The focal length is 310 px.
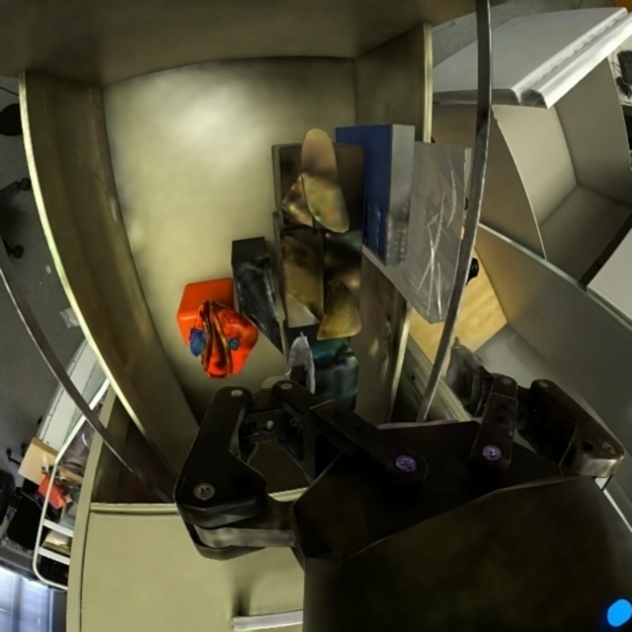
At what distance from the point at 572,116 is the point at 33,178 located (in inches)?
34.48

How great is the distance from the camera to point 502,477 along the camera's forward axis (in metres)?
0.07

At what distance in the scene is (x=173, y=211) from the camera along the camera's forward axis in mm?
354

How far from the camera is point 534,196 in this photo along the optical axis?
546mm

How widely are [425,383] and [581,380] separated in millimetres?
535

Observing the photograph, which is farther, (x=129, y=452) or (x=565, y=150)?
(x=565, y=150)

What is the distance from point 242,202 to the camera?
37.2cm

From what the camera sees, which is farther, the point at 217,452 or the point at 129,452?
the point at 129,452

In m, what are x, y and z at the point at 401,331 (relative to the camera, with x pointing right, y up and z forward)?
(0.093, -0.017, 0.327)

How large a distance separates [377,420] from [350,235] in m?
0.28

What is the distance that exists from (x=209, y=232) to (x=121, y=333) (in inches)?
6.77

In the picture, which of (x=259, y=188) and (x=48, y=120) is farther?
(x=259, y=188)

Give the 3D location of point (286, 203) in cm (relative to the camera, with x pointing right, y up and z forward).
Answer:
(-2.8, 10.9, 28.5)

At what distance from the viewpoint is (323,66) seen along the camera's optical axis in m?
0.29

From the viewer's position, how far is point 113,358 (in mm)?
278

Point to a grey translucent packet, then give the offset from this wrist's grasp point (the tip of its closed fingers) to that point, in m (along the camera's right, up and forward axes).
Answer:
(429, 251), offset (0.058, 0.073, 0.065)

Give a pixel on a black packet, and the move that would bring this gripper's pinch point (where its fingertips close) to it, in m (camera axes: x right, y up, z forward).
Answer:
(261, 304), offset (-0.095, 0.032, 0.153)

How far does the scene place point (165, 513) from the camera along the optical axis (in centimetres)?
19.3

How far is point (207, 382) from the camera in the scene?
0.52 m
